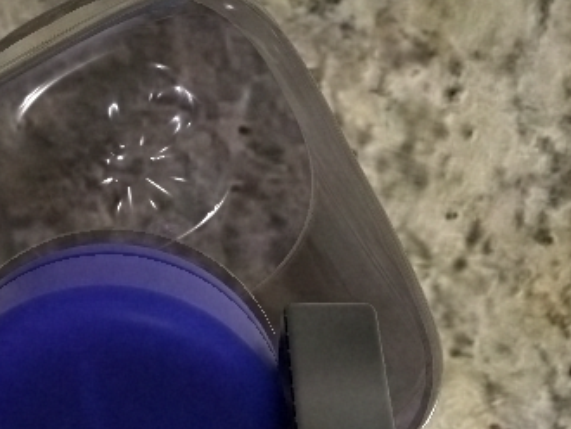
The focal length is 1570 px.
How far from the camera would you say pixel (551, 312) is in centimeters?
45.1 cm
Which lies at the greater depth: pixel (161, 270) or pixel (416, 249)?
pixel (416, 249)
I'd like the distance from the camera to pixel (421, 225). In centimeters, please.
44.3 cm
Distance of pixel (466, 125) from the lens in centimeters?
44.0 cm
